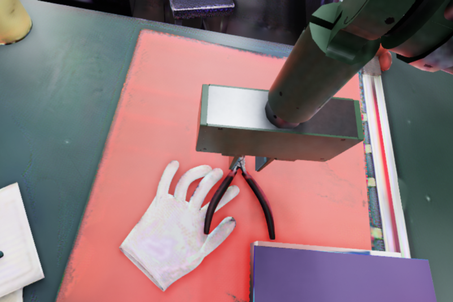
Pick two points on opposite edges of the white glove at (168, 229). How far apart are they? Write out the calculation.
Physical size ~ 17.6 cm
Endpoints: (135, 264), (223, 174)
Size in pixels = sqrt((223 - 135)**2 + (264 - 174)**2) = 126 px
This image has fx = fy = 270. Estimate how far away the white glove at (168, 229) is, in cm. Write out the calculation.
Distance from the camera = focal length * physical size / size in pixels = 270 * 17.6 / 126 = 37.7 cm
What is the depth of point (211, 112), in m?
0.24
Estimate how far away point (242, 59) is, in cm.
51.2
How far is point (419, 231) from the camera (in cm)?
43.2
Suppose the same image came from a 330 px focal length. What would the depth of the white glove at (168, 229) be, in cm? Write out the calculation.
Distance from the camera = focal length * physical size / size in pixels = 330 * 17.6 / 126 = 46.1 cm
